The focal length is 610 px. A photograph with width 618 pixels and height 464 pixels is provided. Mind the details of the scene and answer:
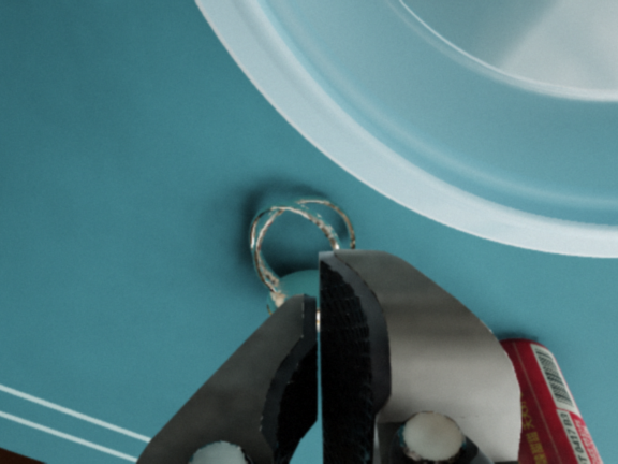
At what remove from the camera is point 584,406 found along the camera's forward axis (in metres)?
0.241

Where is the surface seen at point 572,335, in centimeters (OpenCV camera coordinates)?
(9.3, 3.7, 21.8)

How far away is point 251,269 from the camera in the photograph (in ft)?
0.658

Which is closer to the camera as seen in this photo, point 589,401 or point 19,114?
point 19,114

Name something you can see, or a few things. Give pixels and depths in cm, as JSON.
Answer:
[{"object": "pearl ring", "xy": [300, 284], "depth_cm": 19.1}]

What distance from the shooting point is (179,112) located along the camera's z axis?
0.169 m

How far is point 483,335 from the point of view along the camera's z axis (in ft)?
0.272

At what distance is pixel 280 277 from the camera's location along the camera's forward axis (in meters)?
0.203

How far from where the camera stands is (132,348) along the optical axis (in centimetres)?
22.2

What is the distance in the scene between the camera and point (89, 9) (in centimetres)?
15.3

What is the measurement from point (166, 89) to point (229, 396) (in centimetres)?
9.7

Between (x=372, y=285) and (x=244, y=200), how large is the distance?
10.2 cm

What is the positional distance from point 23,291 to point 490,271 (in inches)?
6.15

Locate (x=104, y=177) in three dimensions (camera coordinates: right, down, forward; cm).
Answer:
(-6.0, -1.6, 18.1)

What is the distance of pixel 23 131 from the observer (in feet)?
0.565

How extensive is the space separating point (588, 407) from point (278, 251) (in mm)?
141

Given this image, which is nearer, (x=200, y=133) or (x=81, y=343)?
(x=200, y=133)

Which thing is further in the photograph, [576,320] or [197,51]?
[576,320]
